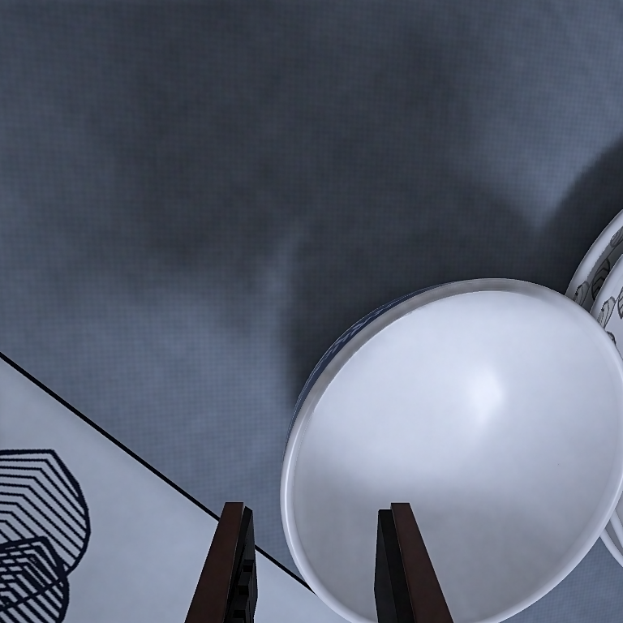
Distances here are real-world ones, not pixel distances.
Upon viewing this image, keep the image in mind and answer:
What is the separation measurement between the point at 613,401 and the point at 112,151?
0.183 m

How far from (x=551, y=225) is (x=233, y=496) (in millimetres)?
168

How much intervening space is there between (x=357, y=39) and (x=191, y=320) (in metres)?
0.113

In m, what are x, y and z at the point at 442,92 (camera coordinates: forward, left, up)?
(0.189, -0.048, 0.080)

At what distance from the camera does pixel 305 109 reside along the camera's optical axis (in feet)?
0.587

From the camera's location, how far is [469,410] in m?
0.208

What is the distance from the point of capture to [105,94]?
0.163 m

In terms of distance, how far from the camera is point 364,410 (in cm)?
19.8

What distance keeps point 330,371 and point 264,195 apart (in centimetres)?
7.4

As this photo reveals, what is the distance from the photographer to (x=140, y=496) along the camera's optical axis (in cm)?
19.5

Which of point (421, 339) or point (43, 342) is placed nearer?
point (43, 342)

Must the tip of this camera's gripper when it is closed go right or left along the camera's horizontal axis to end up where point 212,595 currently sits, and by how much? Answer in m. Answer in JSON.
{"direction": "left", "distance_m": 0.020}

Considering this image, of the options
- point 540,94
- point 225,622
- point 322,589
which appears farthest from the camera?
point 540,94

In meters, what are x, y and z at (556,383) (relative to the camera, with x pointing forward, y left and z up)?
(0.189, -0.089, -0.026)

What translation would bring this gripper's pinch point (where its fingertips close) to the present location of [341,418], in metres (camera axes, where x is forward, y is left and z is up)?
(0.070, -0.010, 0.017)

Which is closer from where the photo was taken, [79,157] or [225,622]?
[225,622]

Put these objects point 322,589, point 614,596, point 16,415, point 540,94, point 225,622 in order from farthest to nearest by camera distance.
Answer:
point 614,596, point 540,94, point 16,415, point 322,589, point 225,622

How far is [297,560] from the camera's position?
0.492ft

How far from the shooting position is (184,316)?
0.604 feet

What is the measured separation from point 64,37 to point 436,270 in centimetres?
14.8

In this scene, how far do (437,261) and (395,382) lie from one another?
0.164 feet

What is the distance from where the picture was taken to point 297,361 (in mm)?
198

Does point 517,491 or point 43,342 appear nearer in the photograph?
point 43,342

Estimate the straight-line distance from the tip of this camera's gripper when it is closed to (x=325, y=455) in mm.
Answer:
67

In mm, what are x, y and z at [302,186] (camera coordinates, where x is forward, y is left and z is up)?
(184, 3, 44)

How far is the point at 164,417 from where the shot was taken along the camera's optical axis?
189 millimetres

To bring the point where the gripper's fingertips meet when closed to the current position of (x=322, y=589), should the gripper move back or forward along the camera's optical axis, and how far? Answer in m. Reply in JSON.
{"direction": "forward", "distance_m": 0.031}
